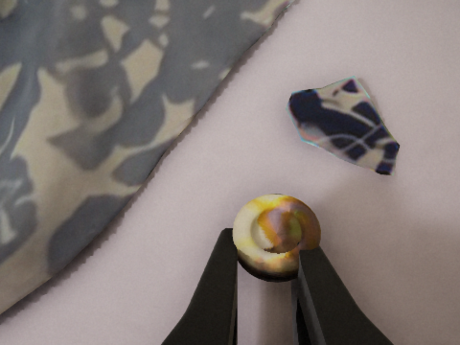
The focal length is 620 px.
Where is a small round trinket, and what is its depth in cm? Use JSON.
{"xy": [270, 218], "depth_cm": 12.9}
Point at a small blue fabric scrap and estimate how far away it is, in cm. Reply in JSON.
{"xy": [344, 122], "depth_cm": 16.6}
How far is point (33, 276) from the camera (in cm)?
14.4
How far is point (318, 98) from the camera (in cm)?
16.7
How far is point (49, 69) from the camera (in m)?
0.157
